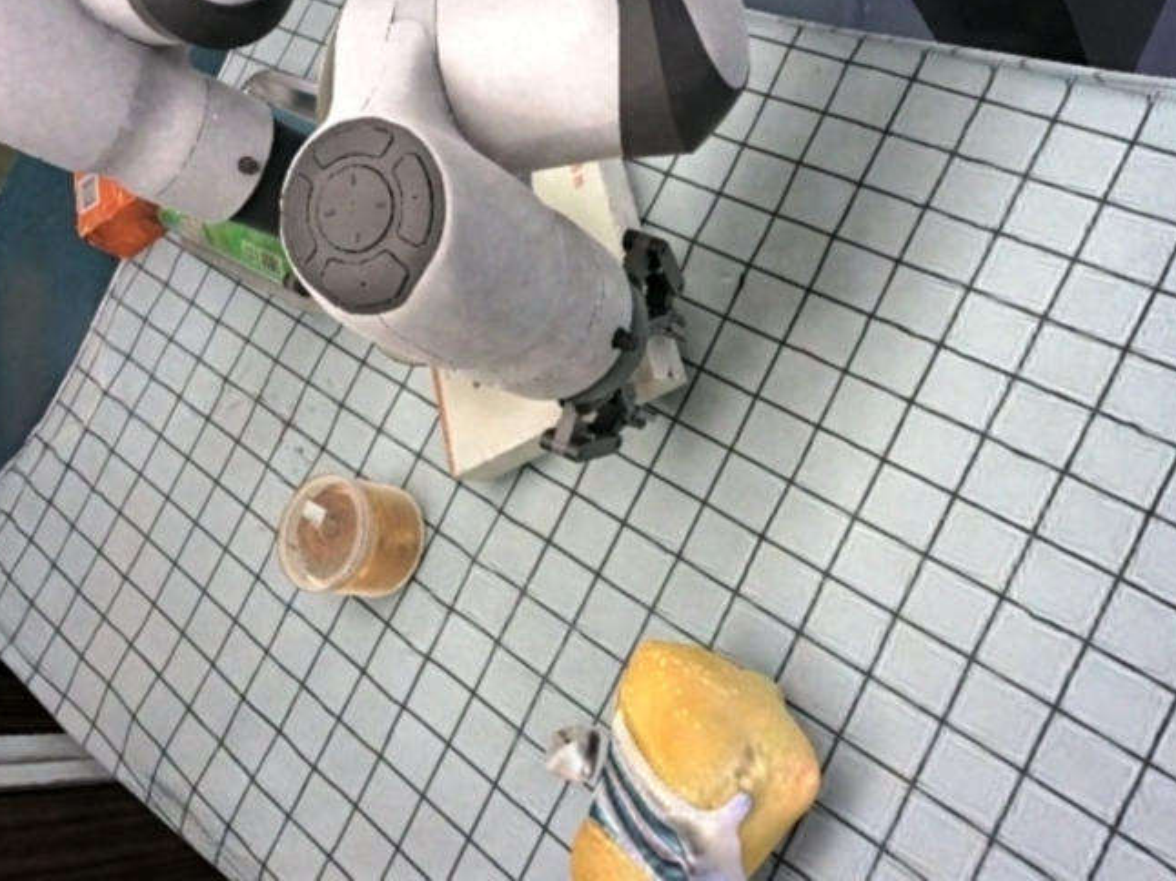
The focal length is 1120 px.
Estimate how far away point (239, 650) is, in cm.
87.6
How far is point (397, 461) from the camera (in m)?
0.851
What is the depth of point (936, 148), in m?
0.700
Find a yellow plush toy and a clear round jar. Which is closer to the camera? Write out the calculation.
Yellow plush toy: at (721, 794), depth ≈ 53.7 cm
Clear round jar: at (377, 574), depth ≈ 78.2 cm
Compare the depths: 53.7 < 78.2
Closer to the camera: yellow plush toy
